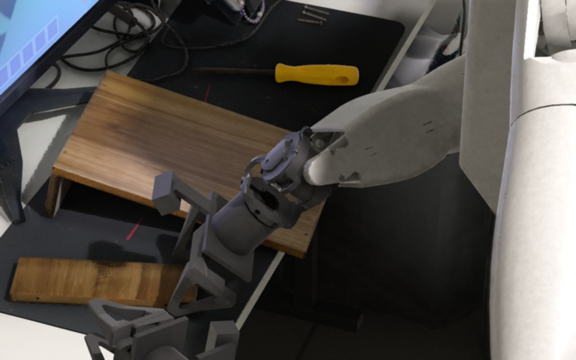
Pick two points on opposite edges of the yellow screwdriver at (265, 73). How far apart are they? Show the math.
Actual size ≈ 20.1 cm
Edges: (203, 72), (358, 75)
Size in pixels = √((358 − 203)² + (75 − 72)²) = 155 px
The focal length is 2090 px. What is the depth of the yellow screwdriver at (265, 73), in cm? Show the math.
Distance = focal length × actual size ÷ size in pixels = 2090 × 20.1 ÷ 155 = 271.0 cm
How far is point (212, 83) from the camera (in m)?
2.683
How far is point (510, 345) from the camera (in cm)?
154.8
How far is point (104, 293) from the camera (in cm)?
232.8
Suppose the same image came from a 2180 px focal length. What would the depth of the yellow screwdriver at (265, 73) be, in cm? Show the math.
Distance = focal length × actual size ÷ size in pixels = 2180 × 20.1 ÷ 155 = 282.7 cm
